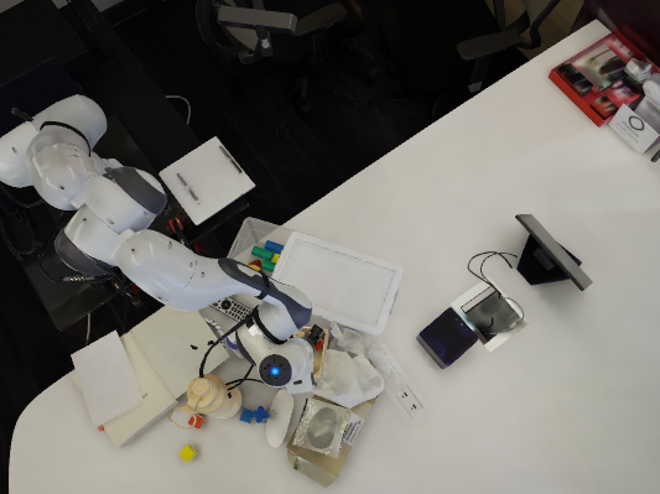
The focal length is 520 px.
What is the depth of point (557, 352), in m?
1.437
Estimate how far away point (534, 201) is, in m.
1.605
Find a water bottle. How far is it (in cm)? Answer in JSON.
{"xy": [232, 405], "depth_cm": 133.6}
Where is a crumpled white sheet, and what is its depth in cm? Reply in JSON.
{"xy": [334, 386], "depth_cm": 136.0}
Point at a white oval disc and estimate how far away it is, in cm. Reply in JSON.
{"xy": [279, 407], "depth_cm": 141.2}
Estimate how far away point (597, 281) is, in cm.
150.5
